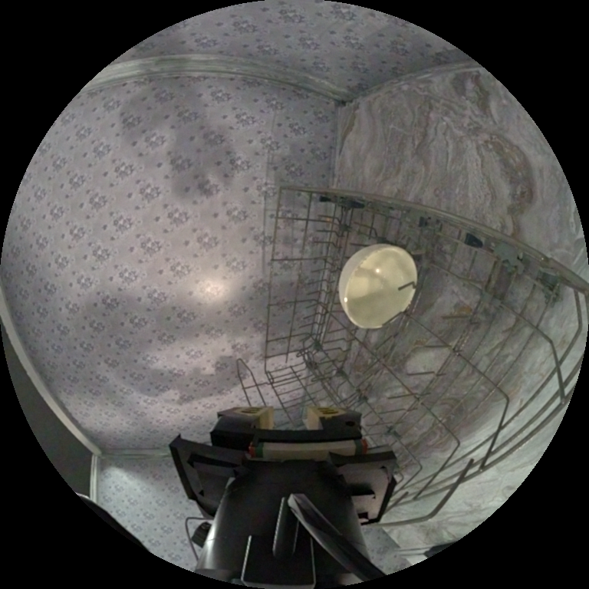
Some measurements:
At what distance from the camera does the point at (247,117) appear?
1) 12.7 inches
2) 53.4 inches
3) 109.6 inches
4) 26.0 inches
1
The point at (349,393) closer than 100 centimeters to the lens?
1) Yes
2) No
1
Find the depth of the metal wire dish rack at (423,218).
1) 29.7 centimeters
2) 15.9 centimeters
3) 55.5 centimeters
2
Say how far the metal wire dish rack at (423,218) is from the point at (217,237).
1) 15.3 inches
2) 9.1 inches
1
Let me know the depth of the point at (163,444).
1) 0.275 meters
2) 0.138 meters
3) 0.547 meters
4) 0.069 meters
3
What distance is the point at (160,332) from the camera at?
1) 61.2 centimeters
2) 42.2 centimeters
2
